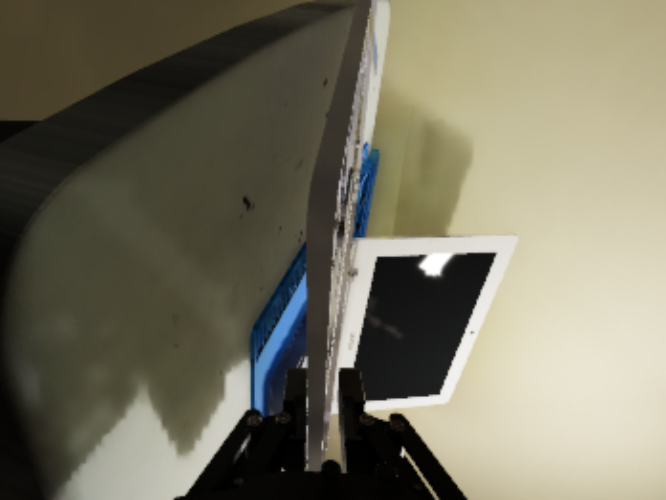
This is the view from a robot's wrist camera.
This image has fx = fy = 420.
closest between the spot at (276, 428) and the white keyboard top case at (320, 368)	The white keyboard top case at (320, 368)
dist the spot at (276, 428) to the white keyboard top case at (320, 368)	1.6 in
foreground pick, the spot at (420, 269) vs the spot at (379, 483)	The spot at (379, 483)
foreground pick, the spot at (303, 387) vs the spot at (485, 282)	The spot at (303, 387)
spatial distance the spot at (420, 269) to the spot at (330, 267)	16.1 in
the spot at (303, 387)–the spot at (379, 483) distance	1.8 in
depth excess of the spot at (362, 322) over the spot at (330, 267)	16.8 in
